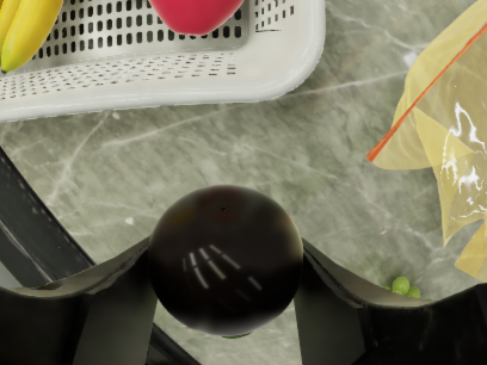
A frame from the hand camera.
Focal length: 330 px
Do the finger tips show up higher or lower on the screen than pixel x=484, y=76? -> In the 2D image, the finger tips appear lower than pixel x=484, y=76.
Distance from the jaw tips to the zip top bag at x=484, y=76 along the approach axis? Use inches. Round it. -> 7 in more.
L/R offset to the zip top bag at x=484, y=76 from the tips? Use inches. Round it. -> Estimate: 10 in to the right.
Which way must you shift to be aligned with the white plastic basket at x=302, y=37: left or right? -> Right, that's it.
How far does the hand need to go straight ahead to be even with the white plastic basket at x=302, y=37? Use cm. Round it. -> 10 cm from the fingertips.
